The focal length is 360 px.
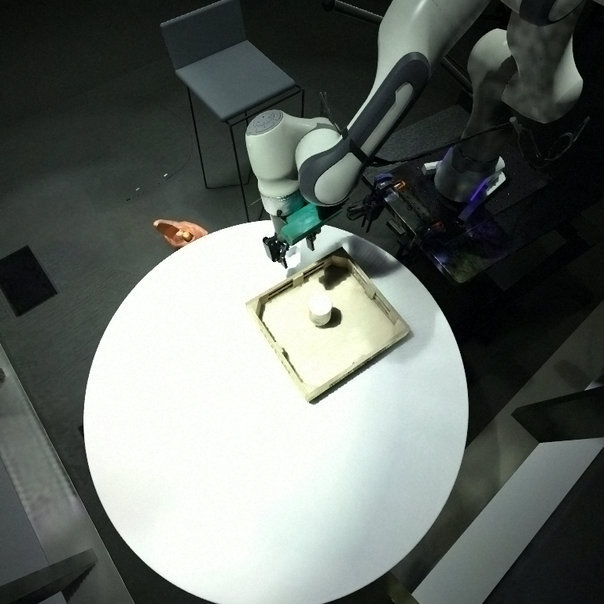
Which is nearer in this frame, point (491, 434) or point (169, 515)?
point (169, 515)

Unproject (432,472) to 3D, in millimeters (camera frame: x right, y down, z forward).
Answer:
(281, 367, 769)

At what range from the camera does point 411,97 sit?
0.52 metres

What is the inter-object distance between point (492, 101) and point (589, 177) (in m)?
0.61

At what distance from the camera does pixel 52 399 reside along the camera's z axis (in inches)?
72.40

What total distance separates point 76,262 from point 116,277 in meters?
0.28

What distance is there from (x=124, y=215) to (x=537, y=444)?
2713 millimetres

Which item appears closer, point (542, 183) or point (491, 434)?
point (542, 183)

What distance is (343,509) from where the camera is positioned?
74.2 centimetres

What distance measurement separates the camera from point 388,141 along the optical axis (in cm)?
122.0

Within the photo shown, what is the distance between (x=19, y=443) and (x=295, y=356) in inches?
67.16

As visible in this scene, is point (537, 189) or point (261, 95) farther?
point (261, 95)

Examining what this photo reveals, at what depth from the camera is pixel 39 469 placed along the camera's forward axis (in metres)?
1.69

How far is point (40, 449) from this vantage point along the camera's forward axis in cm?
173.0

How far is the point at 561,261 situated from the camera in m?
1.21

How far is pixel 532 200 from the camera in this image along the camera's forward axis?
3.706 ft

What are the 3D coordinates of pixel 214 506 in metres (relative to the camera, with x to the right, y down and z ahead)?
(-0.183, 0.426, 0.746)
